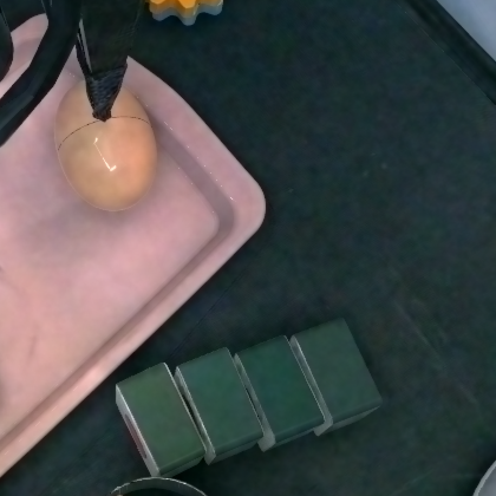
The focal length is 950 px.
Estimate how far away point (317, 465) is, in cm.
38.7
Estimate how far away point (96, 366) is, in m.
0.386
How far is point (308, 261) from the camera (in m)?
0.419
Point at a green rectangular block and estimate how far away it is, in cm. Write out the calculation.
Pixel: (149, 428)
Edges: (137, 374), (182, 471)
Span in pixels = √((182 - 137)² + (471 - 374)²) = 107 px
True span ≈ 4.1 cm
Depth = focal length × true span / span in pixels = 950 × 4.1 / 107 = 36.4 cm
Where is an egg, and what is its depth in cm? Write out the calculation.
Pixel: (92, 164)
Edges: (67, 180), (156, 150)
Span in pixels = √((156 - 67)² + (180 - 150)²) = 94 px
True span ≈ 4.0 cm
Depth = focal length × true span / span in pixels = 950 × 4.0 / 94 = 40.4 cm
